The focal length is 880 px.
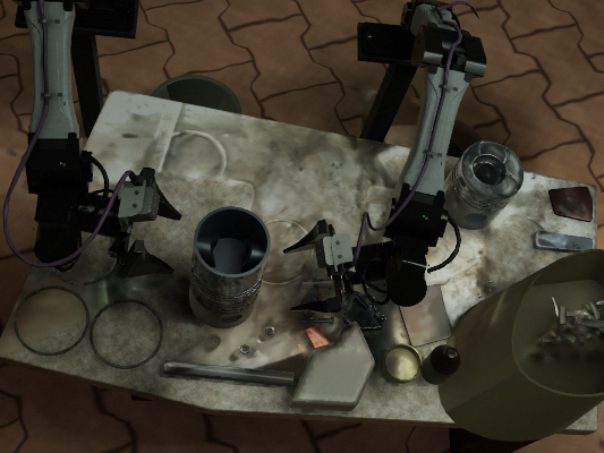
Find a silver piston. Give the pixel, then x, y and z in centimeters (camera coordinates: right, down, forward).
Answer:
[494,182], at (32.2, -7.3, 145.6)

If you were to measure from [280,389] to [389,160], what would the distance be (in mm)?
462

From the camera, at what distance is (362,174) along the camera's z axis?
5.082ft

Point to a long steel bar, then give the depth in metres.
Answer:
[268,375], 1.360 metres

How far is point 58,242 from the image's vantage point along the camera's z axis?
1.172m

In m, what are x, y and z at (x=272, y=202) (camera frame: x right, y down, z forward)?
(-0.051, -0.042, 1.503)

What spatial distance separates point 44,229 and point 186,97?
0.909 metres

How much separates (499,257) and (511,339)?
0.728ft

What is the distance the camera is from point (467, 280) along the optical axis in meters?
1.496

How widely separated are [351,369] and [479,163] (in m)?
0.411

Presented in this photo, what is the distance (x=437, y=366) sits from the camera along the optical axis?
1347 mm

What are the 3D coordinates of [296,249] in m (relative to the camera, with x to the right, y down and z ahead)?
(-0.009, 0.036, 1.368)

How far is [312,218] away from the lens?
1502 millimetres

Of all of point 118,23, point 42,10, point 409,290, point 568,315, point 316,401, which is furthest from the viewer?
point 118,23

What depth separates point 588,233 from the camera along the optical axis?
1566 millimetres

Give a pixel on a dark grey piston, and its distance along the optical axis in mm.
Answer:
(237, 317), 1378 mm

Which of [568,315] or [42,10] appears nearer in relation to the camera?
[42,10]

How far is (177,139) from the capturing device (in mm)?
1525

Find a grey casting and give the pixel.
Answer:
(325,381)

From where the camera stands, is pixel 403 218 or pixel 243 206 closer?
pixel 403 218

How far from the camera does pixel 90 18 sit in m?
1.571
